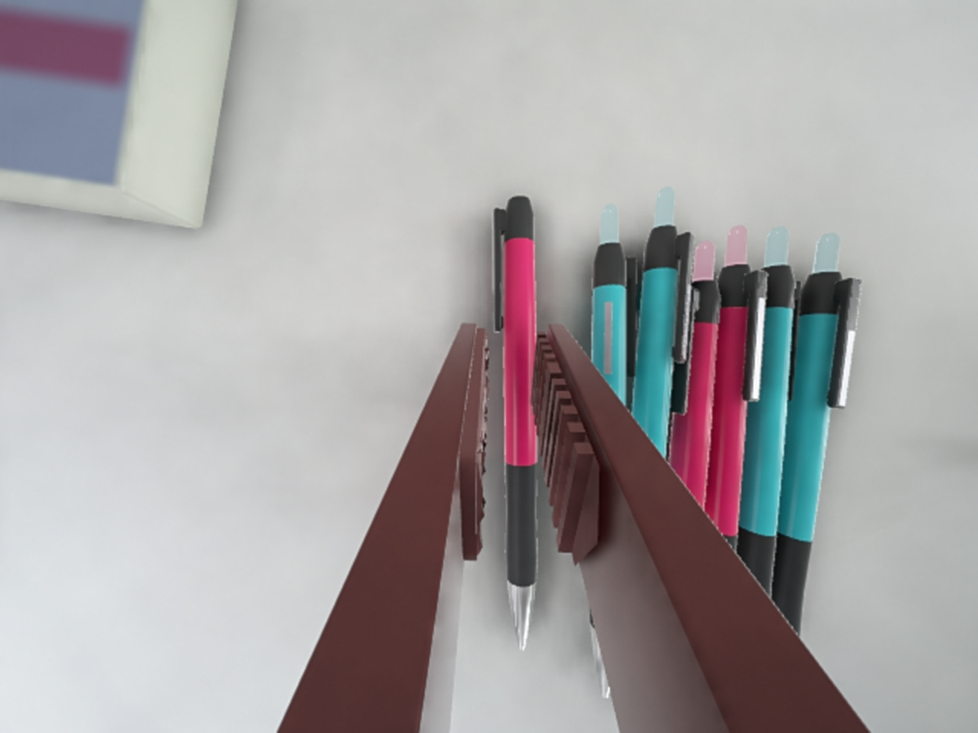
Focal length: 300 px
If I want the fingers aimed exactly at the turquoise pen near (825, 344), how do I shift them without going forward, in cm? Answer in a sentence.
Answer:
Lining the jaws up with the turquoise pen near (825, 344) requires a translation of 9.2 cm to the right and 0.1 cm up.
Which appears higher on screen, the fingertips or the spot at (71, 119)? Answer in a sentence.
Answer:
In the image, the spot at (71, 119) appears higher than the fingertips.
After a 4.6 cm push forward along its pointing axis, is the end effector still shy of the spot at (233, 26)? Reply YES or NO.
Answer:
YES.
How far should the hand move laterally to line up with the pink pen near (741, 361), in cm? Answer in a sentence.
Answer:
The lateral offset of the pink pen near (741, 361) from the gripper fingertips is 6.7 cm to the right.
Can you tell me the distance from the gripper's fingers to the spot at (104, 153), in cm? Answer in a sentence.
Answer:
The gap from the gripper tips to the spot at (104, 153) is around 11.5 cm.
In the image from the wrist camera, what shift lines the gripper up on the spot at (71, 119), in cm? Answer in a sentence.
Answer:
The alignment correction needed for the spot at (71, 119) in the gripper's own frame is 11.1 cm to the left and 5.5 cm up.
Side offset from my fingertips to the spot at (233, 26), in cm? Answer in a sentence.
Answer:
In the left-right direction, the spot at (233, 26) is displaced from the claw by 8.9 cm to the left.
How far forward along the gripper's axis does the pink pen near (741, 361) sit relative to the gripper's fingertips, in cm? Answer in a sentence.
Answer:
The forward distance from the fingertips along the approach axis to the pink pen near (741, 361) is 1.0 cm.
